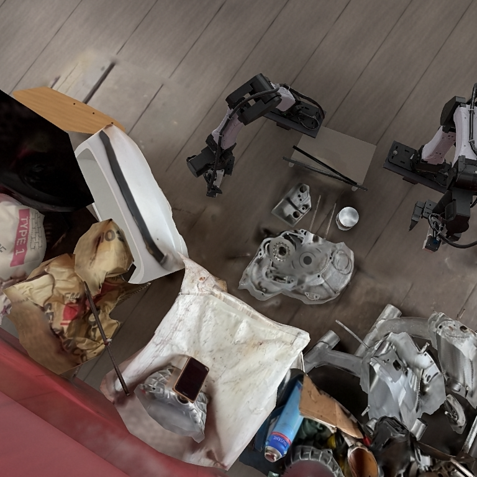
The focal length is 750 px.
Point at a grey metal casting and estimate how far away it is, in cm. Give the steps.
Pixel: (291, 210)
Edge pixels: (281, 220), (309, 189)
Size in pixels = sqrt((309 - 281)^2 + (220 - 189)^2) = 42 px
Actual size: about 13.6 cm
Depth = focal length * actual size / size in pixels = 750 * 13.6 / 42 = 242.9 cm
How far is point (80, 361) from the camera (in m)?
2.128
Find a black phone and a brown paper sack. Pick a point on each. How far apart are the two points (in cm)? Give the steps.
Black phone: at (189, 381), depth: about 197.4 cm
Brown paper sack: at (53, 302), depth: about 211.2 cm
Difference across the image: about 44.0 cm
Depth difference = 211.2 - 197.4 = 13.8 cm
Total distance = sqrt(difference across the image^2 + depth difference^2) = sqrt(44.0^2 + 13.8^2) = 46.1 cm
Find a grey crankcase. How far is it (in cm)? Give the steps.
Pixel: (291, 269)
Edge pixels: (277, 233), (329, 300)
Size in pixels = sqrt((329 - 277)^2 + (300 - 233)^2) = 85 px
Actual size: about 27.1 cm
Depth = focal length * actual size / size in pixels = 750 * 27.1 / 85 = 239.1 cm
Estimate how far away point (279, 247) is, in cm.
237.7
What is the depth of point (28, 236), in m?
2.178
